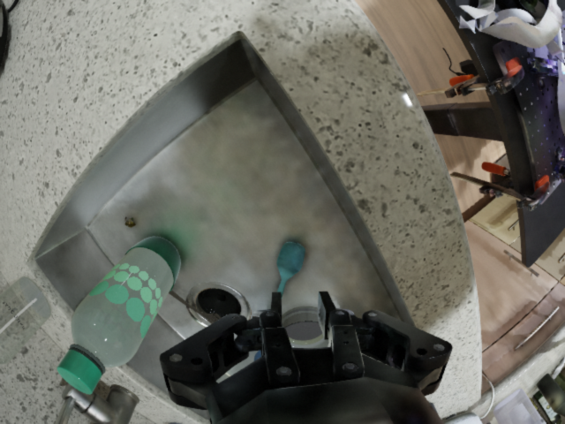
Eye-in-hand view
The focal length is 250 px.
**Question:** Is the point at (68, 176) nearer the camera than the teal utensil seen at (290, 250), or is it the reverse?
(A) the point at (68, 176) (B) the teal utensil seen at (290, 250)
**Answer:** A

**Question:** Looking at this photo, what's the depth of the green bottle seen at (101, 321)?
(A) 18cm (B) 9cm
**Answer:** A

**Question:** Between the point at (413, 312) and the point at (342, 55), what's closest to the camera?
(A) the point at (413, 312) (B) the point at (342, 55)
**Answer:** B

**Question:** Which is closest to the camera between the point at (341, 131) and the point at (407, 56)?
(A) the point at (407, 56) (B) the point at (341, 131)
**Answer:** B

**Question:** depth of the point at (66, 47)
(A) 7cm (B) 4cm (C) 2cm (D) 14cm
**Answer:** D

**Question:** Looking at this photo, what's the depth of the point at (86, 116)?
(A) 10cm (B) 16cm
**Answer:** B

**Question:** How far is it from the teal utensil seen at (290, 250) over to the green bottle seen at (101, 321)?
(A) 16cm (B) 45cm (C) 27cm (D) 9cm
**Answer:** C

